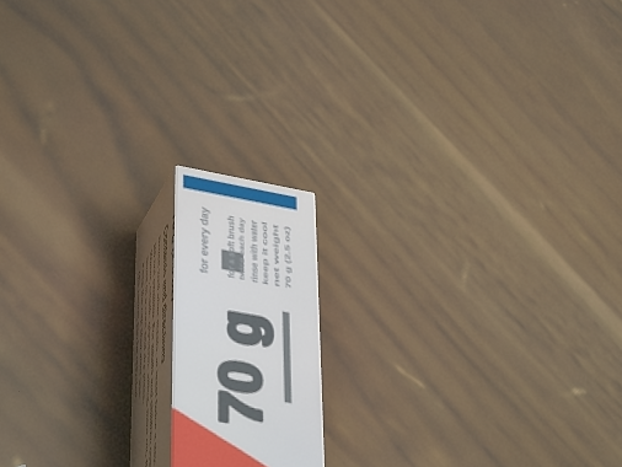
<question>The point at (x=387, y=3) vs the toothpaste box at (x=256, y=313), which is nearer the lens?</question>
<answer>the toothpaste box at (x=256, y=313)</answer>
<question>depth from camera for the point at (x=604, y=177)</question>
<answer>19.5 inches</answer>
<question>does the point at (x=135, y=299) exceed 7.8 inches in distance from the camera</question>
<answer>yep</answer>
